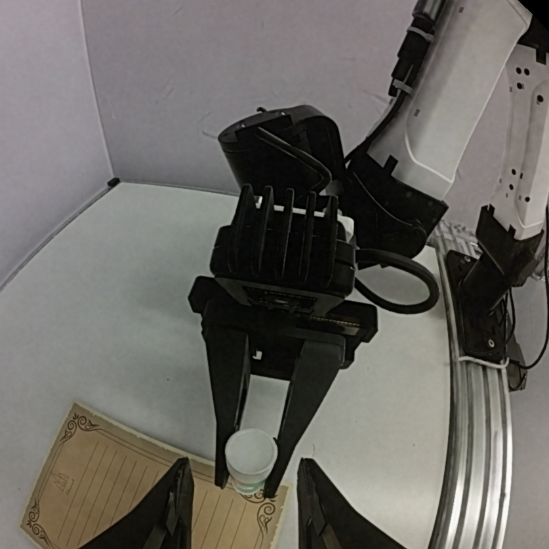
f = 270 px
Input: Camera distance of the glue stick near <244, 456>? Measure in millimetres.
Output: Approximately 82 mm
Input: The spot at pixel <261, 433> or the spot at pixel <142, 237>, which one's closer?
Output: The spot at pixel <261, 433>
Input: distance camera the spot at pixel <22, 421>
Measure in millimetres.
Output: Approximately 184 mm
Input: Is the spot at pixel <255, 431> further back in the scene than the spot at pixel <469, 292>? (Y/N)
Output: N
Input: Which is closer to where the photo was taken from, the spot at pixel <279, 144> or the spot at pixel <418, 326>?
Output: The spot at pixel <279, 144>
